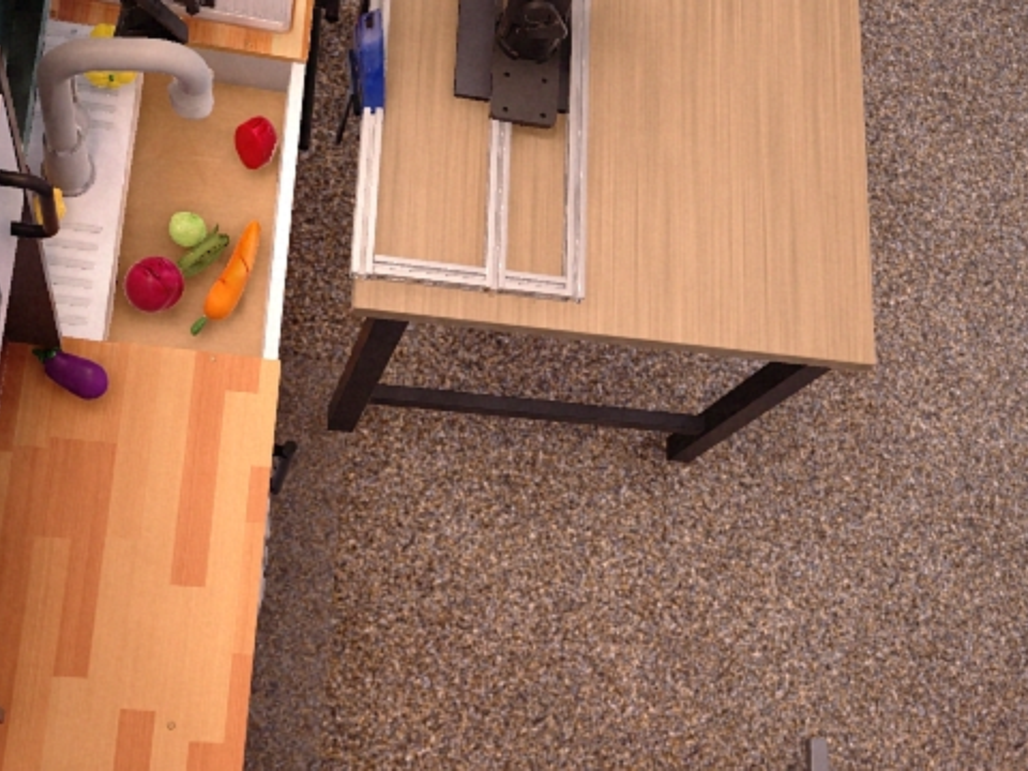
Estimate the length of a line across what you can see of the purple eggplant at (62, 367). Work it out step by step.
Real size ≈ 7.5 cm
Endpoints: (32, 352), (106, 389)
Apparent size = sqrt((106 - 32)^2 + (389 - 352)^2) = 83 px
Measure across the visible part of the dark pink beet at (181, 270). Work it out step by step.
Real size ≈ 11.3 cm
Endpoints: (126, 298), (224, 249)
Apparent size = sqrt((224 - 126)^2 + (298 - 249)^2) = 110 px
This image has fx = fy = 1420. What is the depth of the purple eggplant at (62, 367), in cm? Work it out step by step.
Depth = focal length * real size / apparent size = 1420 * 7.5 / 83 = 128.3 cm
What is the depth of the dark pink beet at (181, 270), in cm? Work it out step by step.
Depth = focal length * real size / apparent size = 1420 * 11.3 / 110 = 145.9 cm
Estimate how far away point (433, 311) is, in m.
1.397
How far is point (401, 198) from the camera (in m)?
1.422
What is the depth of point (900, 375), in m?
2.122
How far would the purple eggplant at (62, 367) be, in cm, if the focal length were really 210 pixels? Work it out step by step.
Depth = focal length * real size / apparent size = 210 * 7.5 / 83 = 19.0 cm
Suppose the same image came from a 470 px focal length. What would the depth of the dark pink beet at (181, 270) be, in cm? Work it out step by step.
Depth = focal length * real size / apparent size = 470 * 11.3 / 110 = 48.3 cm
